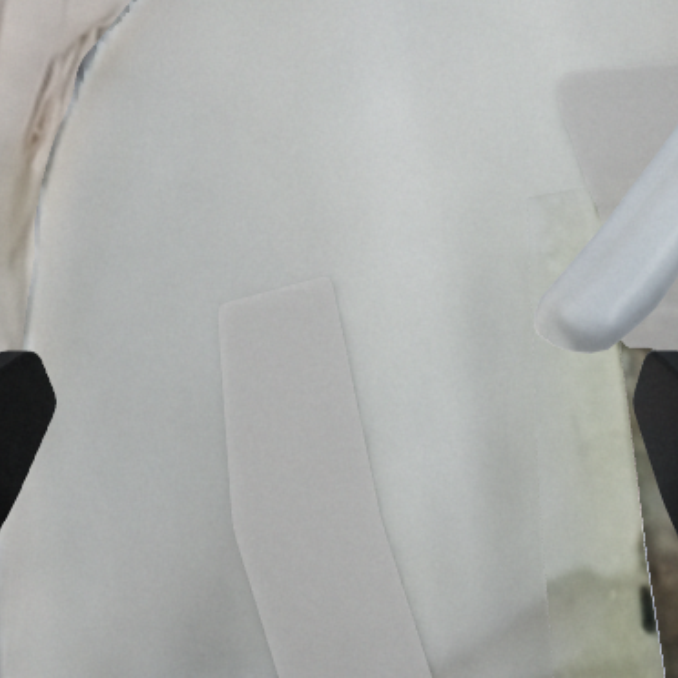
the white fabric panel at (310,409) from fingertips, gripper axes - 3.5cm left, 14.0cm down and 15.6cm forward
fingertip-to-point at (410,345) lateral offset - 1.8cm right
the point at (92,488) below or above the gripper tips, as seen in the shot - below
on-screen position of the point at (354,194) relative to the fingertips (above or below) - above
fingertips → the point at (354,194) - 24.9cm
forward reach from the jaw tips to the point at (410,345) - 18.2cm
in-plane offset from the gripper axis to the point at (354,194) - 1.4cm left and 5.3cm down
